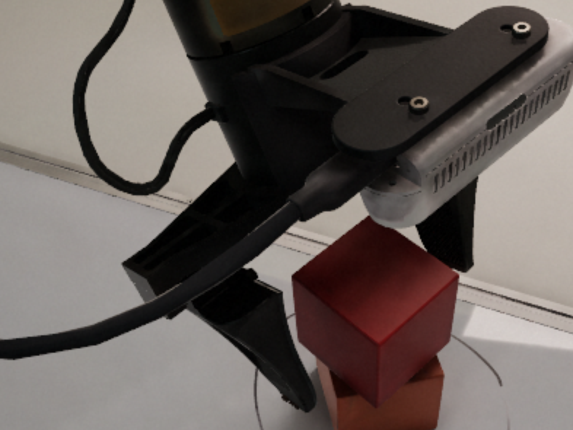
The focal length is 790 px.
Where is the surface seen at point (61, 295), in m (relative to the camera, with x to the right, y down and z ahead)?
(-0.130, 0.046, 0.458)

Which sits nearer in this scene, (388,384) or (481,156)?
(481,156)

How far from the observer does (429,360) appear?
1.155ft

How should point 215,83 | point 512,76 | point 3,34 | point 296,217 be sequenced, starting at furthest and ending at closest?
point 3,34 → point 215,83 → point 512,76 → point 296,217

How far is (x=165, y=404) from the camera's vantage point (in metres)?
0.40

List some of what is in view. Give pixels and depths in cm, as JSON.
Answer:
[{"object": "orange cube", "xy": [420, 417], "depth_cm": 37.2}, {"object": "red cube", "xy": [369, 305], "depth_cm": 31.5}]

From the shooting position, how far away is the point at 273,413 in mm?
396

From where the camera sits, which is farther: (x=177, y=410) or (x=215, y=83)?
(x=177, y=410)

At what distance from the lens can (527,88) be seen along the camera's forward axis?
0.23m

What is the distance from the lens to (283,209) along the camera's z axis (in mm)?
205

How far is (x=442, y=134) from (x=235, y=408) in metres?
0.23

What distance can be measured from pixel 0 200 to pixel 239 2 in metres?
0.33

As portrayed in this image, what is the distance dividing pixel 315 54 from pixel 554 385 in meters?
0.23

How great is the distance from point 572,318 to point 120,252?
26.0cm

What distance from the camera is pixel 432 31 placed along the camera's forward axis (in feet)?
0.80

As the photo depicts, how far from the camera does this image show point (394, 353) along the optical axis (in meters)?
0.32

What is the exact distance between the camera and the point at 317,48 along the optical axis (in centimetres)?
25.7

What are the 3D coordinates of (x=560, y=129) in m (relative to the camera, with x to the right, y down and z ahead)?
(0.185, -0.058, 0.536)
